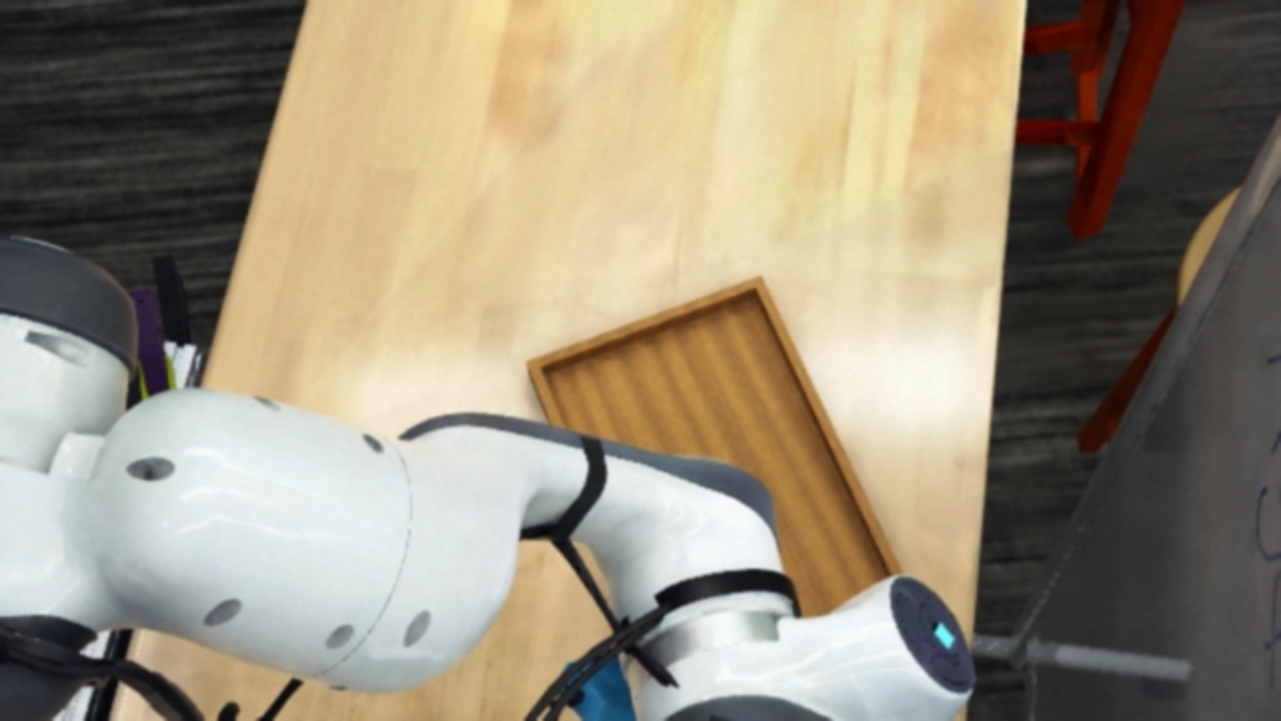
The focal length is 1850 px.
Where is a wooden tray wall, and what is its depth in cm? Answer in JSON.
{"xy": [679, 317], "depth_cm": 139.1}
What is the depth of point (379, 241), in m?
1.449
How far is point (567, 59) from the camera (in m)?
1.515
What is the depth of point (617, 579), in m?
0.983
